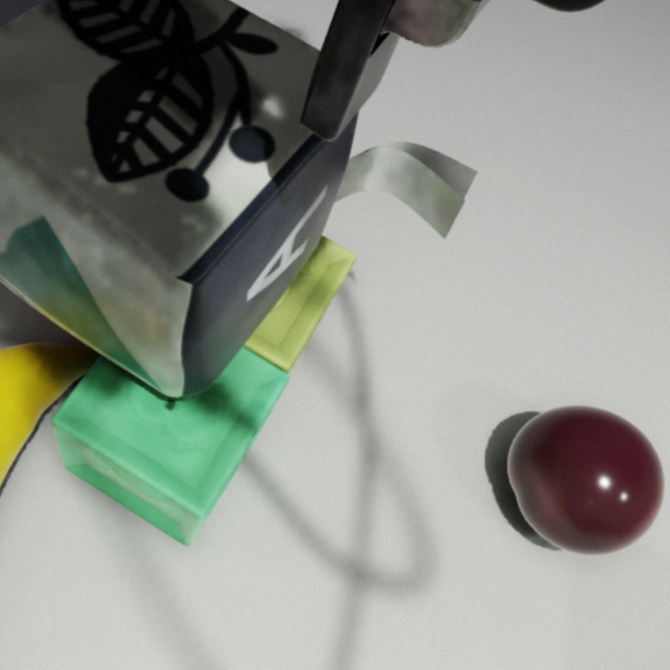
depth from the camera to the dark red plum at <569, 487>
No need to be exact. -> Roughly 10 in
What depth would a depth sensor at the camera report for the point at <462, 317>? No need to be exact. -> Roughly 13 in
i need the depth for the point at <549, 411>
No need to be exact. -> Roughly 11 in
